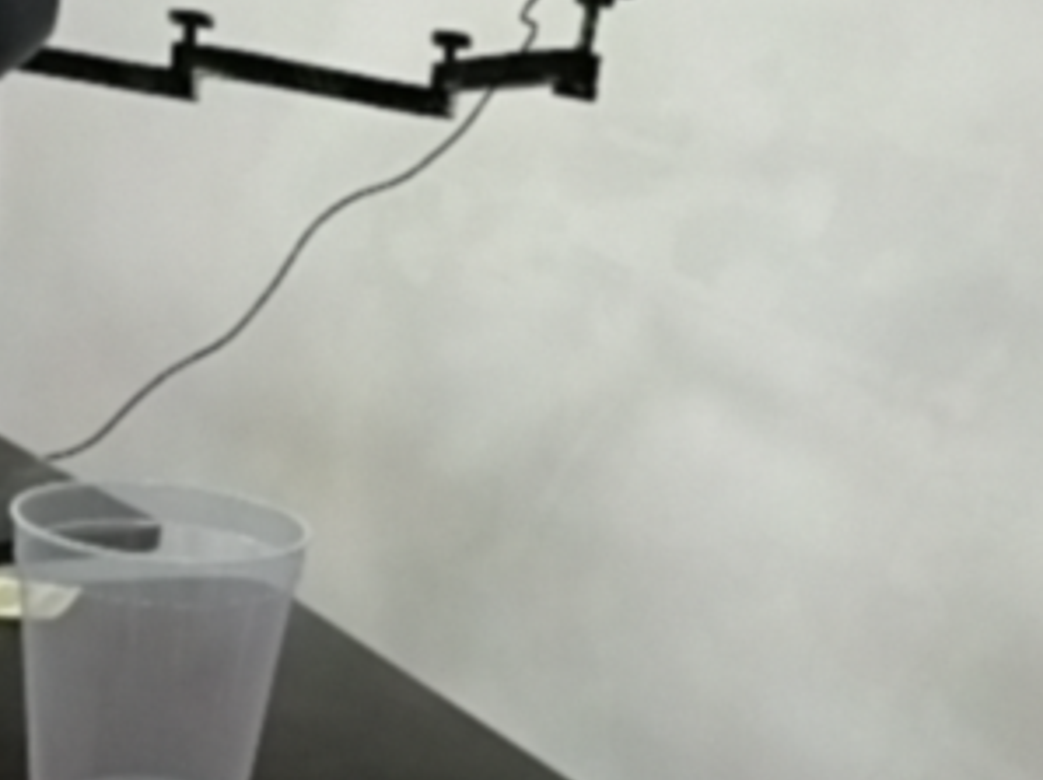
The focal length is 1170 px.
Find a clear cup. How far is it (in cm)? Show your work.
Position in the image: (201, 606)
Opposite edges: (24, 682), (273, 682)
Size in pixels = 273 - 24 = 249 px
Real size ≈ 7.5 cm
Distance = focal length × real size / size in pixels = 1170 × 7.5 / 249 = 35.2 cm
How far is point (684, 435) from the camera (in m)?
1.23
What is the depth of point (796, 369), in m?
1.13
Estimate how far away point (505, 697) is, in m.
1.44
